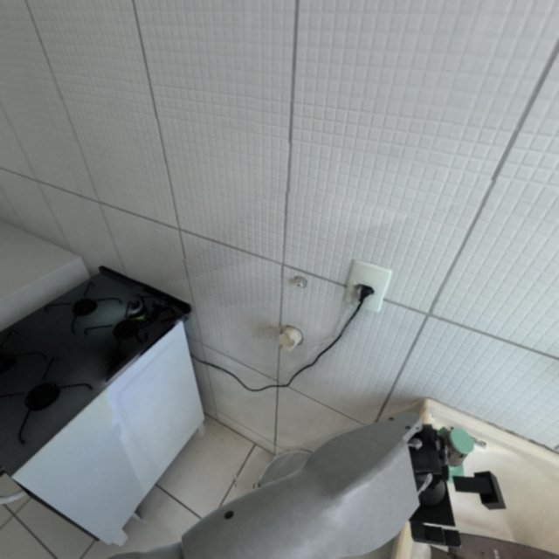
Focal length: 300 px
Query: Answer this for the image: pixel 42,411 closer to the camera than the white wall outlet @ 378,279? True or false?
Result: False
Query: Estimate depth: the black power cord @ 363,291.
Result: About 66 centimeters
Query: Estimate how far from the lens pixel 508,446 is.
Result: About 71 centimeters
